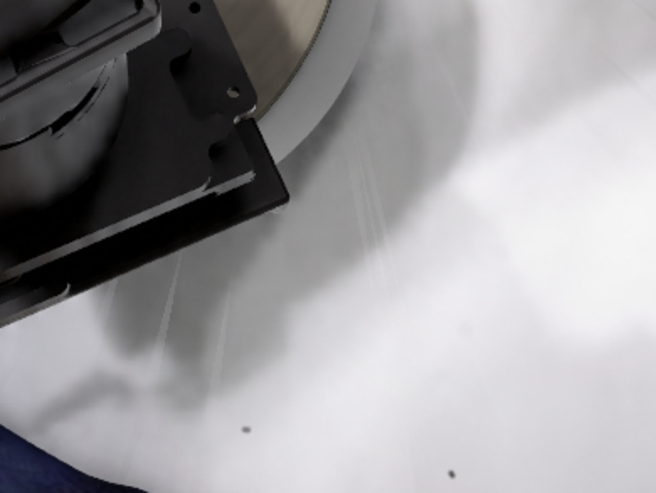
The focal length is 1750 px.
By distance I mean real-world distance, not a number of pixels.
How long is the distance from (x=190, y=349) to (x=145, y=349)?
0.044ft

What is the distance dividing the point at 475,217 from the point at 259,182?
0.12 metres

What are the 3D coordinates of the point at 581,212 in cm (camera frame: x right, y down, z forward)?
(7.0, -0.9, 48.5)

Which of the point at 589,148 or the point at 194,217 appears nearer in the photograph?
the point at 194,217

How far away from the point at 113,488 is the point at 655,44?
0.642 ft

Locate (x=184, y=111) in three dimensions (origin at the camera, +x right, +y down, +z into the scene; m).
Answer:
(-0.030, -0.028, 0.360)

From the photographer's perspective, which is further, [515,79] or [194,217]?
[515,79]

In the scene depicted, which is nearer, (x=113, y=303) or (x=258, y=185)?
(x=258, y=185)

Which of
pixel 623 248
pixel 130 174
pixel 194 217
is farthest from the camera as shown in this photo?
pixel 623 248

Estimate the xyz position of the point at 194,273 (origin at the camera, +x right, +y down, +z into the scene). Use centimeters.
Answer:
(-3.8, 0.8, 50.1)

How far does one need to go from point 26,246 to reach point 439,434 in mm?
173

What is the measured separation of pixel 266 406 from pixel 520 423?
7.2 centimetres

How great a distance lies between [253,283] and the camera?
49.8 cm

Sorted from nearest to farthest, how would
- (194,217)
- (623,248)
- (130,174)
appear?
(130,174) → (194,217) → (623,248)

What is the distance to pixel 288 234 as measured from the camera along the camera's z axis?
497 millimetres

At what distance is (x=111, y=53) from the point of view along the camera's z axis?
0.721 ft

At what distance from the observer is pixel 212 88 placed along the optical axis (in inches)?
14.45

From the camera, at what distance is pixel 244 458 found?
49.7 centimetres

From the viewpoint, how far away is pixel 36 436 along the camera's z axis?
0.51 meters

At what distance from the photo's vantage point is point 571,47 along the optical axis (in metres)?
0.49

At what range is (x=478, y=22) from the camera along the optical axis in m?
0.49

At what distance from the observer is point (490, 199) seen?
1.603ft

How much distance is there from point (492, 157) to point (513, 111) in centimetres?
1.4
